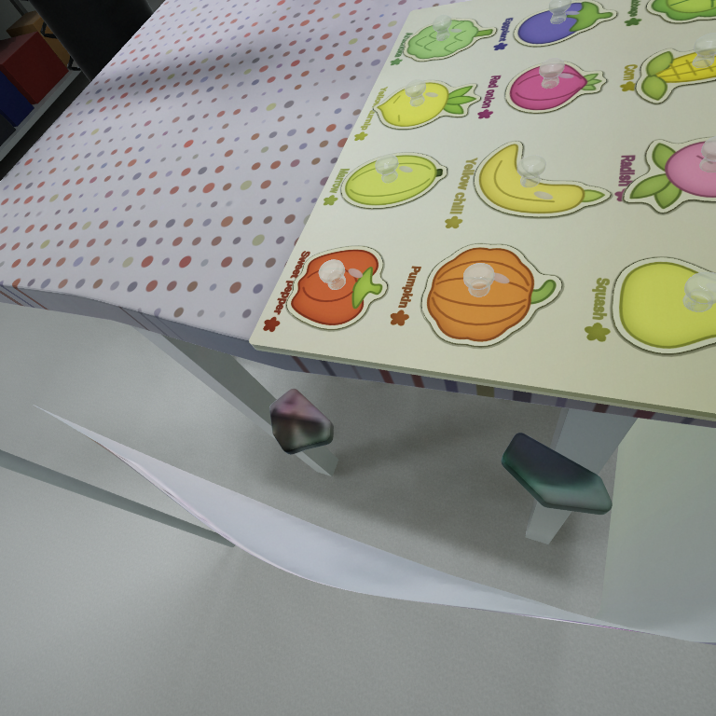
**Estimate the distance between the camera and the puzzle board near (x=436, y=224).**
about 8.4 in

**What is the depth value of pixel (x=538, y=203)?**
about 7.9 in

**Need depth of pixel (x=199, y=409) from the camera.**
about 45.0 in

**Tell me the distance between the camera and pixel (x=713, y=674).**
about 25.2 in

**Distance of pixel (x=159, y=27) relative to the puzzle board near (x=436, y=224)?**
about 18.9 in

**How far away does pixel (x=326, y=231) sit from the point where this was shot?**
about 9.1 in

